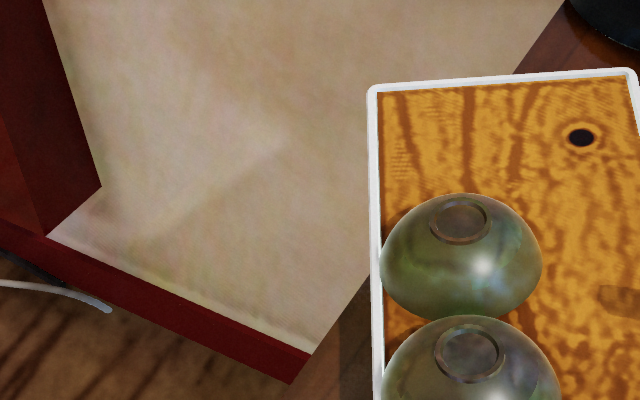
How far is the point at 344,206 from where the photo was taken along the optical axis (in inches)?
55.43

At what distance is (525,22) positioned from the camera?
1.089 metres

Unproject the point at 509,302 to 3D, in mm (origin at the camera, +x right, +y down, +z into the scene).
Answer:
(91, 49, 634)

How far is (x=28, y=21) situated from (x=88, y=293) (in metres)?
0.525

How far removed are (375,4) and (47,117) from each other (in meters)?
0.517

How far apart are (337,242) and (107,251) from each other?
444mm

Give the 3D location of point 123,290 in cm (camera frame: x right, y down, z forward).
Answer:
(-26.8, 12.3, 179.0)

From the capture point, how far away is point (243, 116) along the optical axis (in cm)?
139.8

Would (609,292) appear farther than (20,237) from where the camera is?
No

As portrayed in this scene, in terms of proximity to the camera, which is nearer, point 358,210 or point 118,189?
point 358,210

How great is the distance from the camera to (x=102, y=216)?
1.722 m

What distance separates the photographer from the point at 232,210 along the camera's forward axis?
153.7cm

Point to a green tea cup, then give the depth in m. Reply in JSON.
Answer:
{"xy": [491, 269], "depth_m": 0.628}

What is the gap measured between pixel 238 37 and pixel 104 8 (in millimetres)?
180

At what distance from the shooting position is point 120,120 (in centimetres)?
153.7

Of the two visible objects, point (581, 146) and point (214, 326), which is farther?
point (214, 326)

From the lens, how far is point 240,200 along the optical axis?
151.3 centimetres

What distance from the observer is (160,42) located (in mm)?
1389
